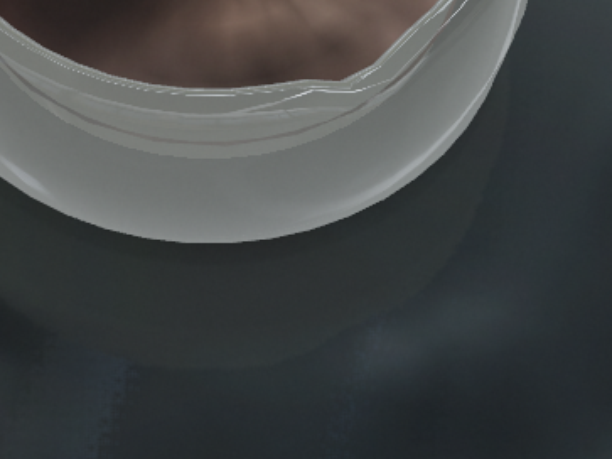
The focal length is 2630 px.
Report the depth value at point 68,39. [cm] 40.9
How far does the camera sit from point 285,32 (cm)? 41.1
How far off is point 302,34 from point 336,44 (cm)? 0.6
